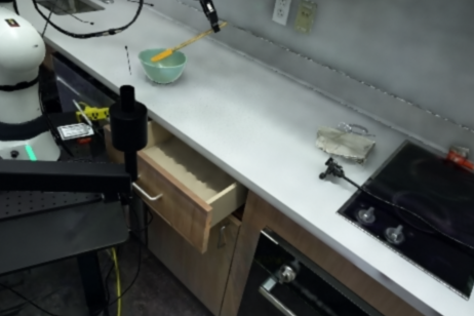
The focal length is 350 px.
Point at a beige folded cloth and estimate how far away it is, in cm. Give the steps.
Location: (332, 144)
Edge pixels: (317, 135), (369, 153)
Span in the image = sqrt((369 - 317)**2 + (153 - 135)**2) = 55 px
Real span ~ 16.8 cm
Depth = focal length * real span / span in the image = 350 * 16.8 / 55 = 106.9 cm
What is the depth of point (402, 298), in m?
0.72
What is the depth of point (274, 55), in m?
1.45
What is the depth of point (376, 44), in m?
1.18
